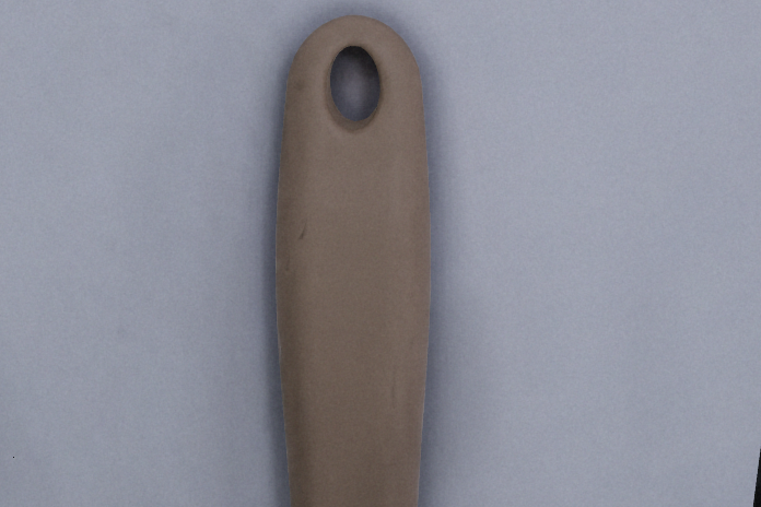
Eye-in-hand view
Question: By how much, and which way, is the point at column 55, row 350 off to the side of the gripper? I need it in cm.
Answer: 5.0 cm to the left.

Question: What's the depth of the point at column 55, row 350 in this frame? I need it in cm.
Answer: It's 20.5 cm away.

Question: How far in front of the tool tip does the point at column 355, row 361 sit along the tool axis, ignoring sideways offset? I need it in cm.
Answer: About 6.2 cm, forward only.

